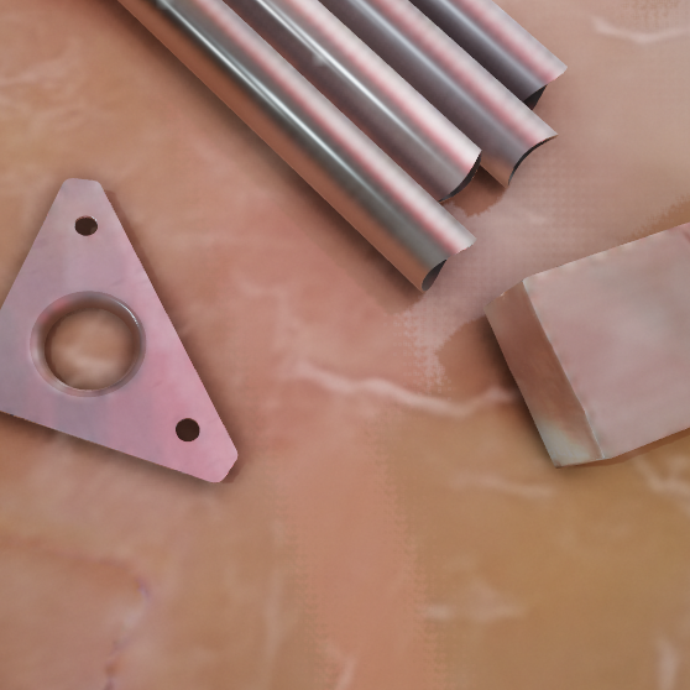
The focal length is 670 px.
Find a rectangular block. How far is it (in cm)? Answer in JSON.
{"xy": [647, 338], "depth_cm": 27.0}
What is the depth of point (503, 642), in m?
0.258
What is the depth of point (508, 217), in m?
0.325
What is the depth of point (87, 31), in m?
0.317
